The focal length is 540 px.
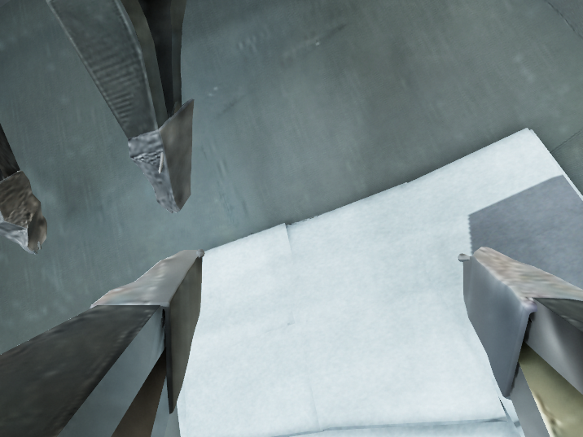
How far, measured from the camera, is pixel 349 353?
29.2cm

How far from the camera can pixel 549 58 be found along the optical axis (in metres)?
0.34

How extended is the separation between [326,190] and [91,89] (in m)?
0.23

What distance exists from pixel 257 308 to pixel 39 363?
0.857 feet

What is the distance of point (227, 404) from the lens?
0.31m

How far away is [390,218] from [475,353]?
0.299ft

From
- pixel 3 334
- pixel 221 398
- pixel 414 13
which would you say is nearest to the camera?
pixel 221 398

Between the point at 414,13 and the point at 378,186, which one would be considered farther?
the point at 414,13

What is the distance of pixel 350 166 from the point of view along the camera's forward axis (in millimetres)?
354

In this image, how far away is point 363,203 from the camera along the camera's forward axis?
33.3 cm

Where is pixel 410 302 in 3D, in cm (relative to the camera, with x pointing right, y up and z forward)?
(6.5, -4.6, 29.5)

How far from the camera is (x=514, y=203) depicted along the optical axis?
0.978 ft

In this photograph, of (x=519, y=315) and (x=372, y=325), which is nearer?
(x=519, y=315)

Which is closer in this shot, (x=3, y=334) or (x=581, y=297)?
(x=581, y=297)

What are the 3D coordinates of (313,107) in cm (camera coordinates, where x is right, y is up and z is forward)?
(1.5, 7.7, 37.6)

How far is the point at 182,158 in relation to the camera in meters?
0.18

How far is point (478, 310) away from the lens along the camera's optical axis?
0.378 ft

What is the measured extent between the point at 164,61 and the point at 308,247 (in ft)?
0.60

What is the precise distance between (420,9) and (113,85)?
0.929ft

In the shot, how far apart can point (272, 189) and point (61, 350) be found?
11.56 inches

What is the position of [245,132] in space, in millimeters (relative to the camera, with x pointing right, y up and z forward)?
(-33, 62, 387)

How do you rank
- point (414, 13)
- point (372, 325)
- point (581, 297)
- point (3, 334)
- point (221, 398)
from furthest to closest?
point (3, 334) → point (414, 13) → point (221, 398) → point (372, 325) → point (581, 297)

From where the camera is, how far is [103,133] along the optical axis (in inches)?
16.81
